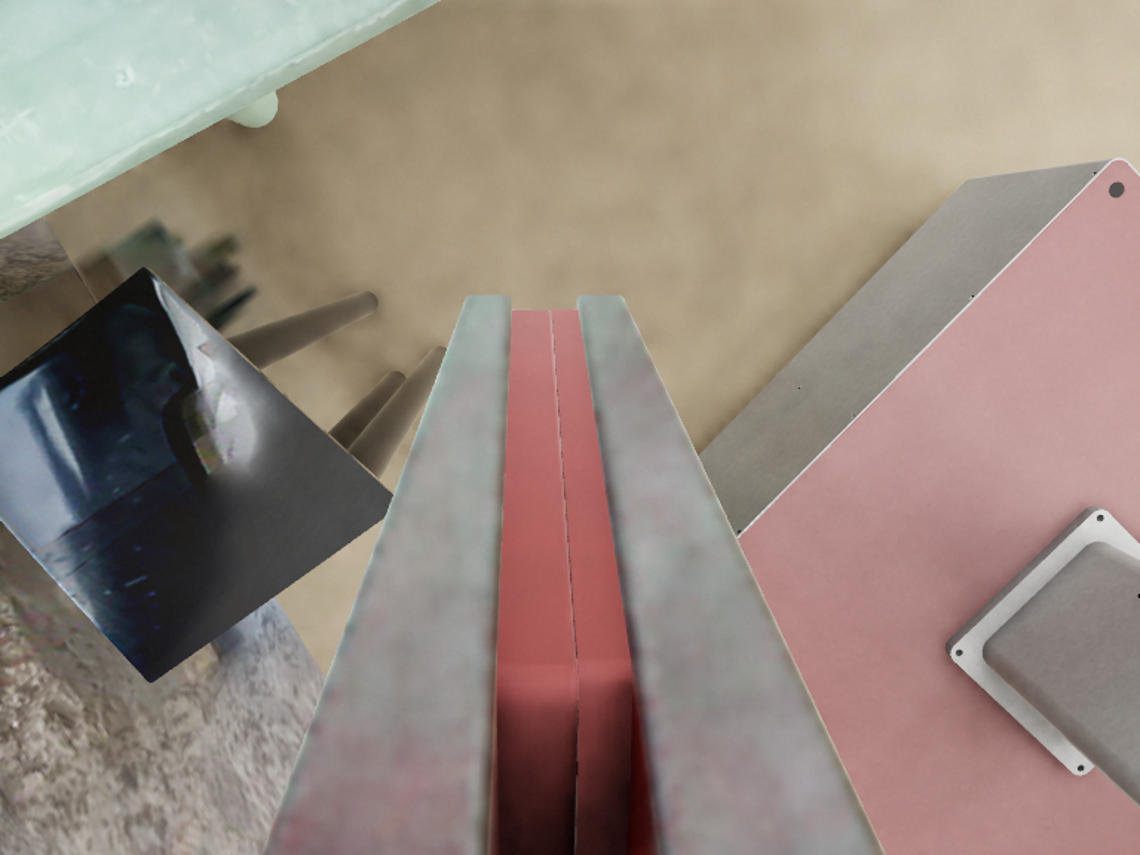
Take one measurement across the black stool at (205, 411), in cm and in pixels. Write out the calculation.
Actual span: about 15.9 cm
Edges: (111, 291), (323, 562)
Span in the image = sqrt((323 - 111)^2 + (562 - 291)^2) = 344 px
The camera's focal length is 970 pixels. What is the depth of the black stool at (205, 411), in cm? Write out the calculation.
Depth = focal length * actual span / span in the image = 970 * 15.9 / 344 = 44.8 cm
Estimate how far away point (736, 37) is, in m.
1.015
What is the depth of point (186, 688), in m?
0.840
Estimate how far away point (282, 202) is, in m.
1.027
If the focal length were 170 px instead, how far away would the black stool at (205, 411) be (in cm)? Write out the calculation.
Depth = focal length * actual span / span in the image = 170 * 15.9 / 344 = 7.9 cm
